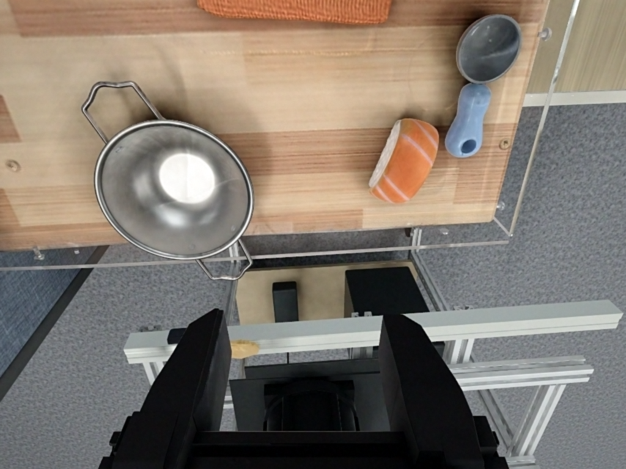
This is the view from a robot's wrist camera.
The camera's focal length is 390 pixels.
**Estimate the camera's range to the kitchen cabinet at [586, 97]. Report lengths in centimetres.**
37.7 centimetres.

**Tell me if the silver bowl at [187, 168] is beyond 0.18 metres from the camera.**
yes

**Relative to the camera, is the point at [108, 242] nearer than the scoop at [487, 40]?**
no

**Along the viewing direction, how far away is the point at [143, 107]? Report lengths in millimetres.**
The depth is 243 millimetres.

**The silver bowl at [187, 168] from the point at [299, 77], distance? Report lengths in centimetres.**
approx 9.6 centimetres

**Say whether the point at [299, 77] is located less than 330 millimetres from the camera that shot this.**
yes

